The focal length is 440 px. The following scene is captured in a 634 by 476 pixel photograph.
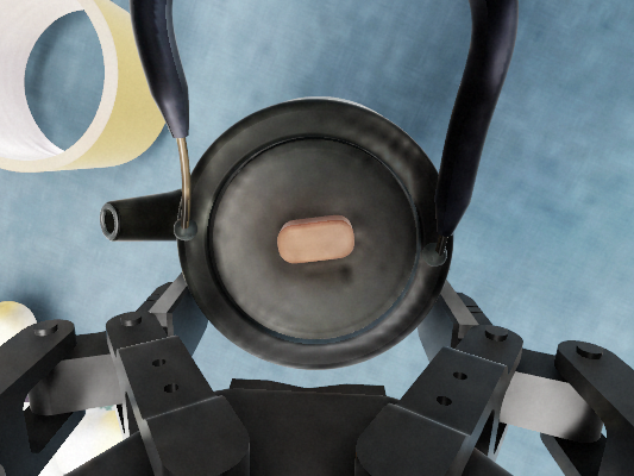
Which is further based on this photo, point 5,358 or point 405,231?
point 405,231

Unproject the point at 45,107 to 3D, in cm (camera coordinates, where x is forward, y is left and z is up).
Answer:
(26.2, 16.5, 7.9)

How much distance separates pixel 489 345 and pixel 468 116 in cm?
5.2

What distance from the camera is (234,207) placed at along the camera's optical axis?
4.87 inches

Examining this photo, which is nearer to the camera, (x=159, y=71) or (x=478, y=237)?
(x=159, y=71)

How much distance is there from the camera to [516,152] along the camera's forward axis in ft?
0.871

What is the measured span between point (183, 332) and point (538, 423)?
0.305 feet

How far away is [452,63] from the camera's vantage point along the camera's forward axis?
0.838 ft

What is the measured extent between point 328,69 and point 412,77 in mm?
48

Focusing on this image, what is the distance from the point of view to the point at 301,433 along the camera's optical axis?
0.244 ft

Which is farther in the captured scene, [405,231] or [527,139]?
[527,139]

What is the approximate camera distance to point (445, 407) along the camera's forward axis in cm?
7.3

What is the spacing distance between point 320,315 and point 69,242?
22.1 centimetres

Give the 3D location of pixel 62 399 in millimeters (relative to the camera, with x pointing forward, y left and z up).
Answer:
(102, 60, -38)

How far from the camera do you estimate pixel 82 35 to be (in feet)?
0.831

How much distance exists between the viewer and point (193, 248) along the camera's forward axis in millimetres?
125

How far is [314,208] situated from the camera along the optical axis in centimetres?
12.8
